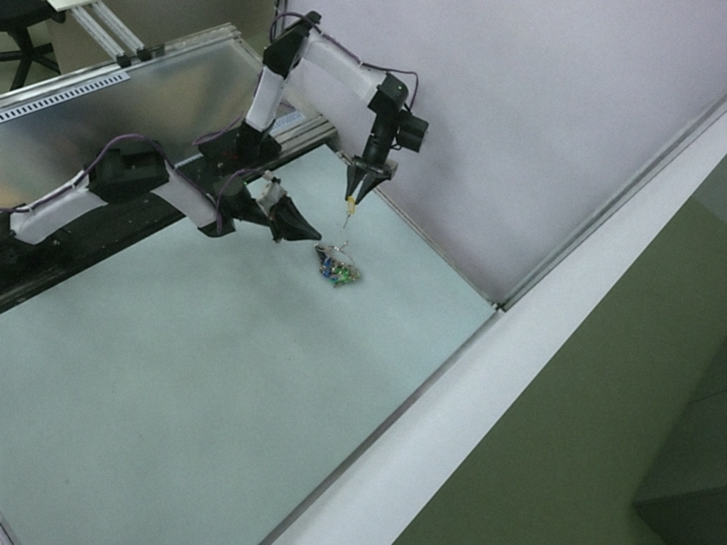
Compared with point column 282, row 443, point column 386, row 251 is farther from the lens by 31.8 cm.
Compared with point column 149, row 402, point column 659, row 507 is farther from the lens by 82.6 cm.
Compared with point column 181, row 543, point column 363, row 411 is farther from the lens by 20.9 cm.
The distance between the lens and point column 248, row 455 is 103.2 cm.
